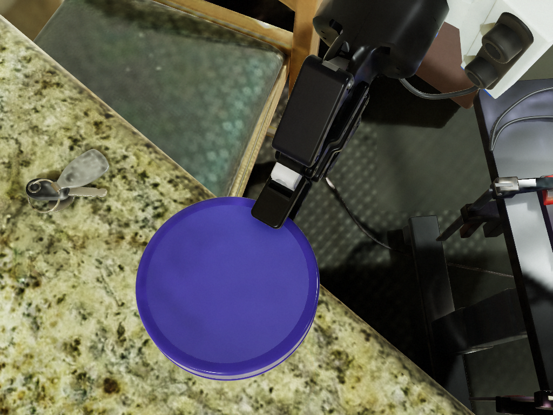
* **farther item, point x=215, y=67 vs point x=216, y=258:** point x=215, y=67
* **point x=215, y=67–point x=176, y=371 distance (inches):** 22.8
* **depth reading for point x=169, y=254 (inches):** 13.5
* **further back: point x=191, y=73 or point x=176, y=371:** point x=191, y=73
